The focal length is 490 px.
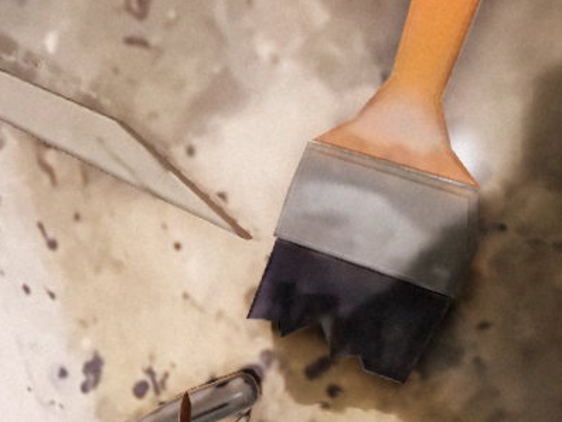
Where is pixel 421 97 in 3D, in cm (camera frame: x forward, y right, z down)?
(14.9, 3.9, -3.2)

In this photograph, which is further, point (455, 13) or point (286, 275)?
point (286, 275)

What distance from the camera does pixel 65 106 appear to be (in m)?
0.20

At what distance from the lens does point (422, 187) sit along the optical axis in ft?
0.49

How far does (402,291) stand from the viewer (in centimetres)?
15.5

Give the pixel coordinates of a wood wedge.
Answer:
(65, 135)

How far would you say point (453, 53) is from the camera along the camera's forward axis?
14.7cm

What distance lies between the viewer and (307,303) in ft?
0.55

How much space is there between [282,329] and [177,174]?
68 millimetres

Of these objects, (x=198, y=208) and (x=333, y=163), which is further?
(x=198, y=208)

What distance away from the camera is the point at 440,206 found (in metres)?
0.15

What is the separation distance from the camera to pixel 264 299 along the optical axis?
6.78 inches

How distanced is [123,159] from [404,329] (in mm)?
119

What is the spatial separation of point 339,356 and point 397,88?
8.7 cm

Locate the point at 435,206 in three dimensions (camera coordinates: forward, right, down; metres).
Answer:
(0.148, 0.044, -0.001)

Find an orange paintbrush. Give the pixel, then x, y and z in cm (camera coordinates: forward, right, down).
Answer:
(380, 248), at (15.3, 3.0, 1.2)

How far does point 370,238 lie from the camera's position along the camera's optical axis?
0.15 m

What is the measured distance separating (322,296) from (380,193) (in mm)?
39
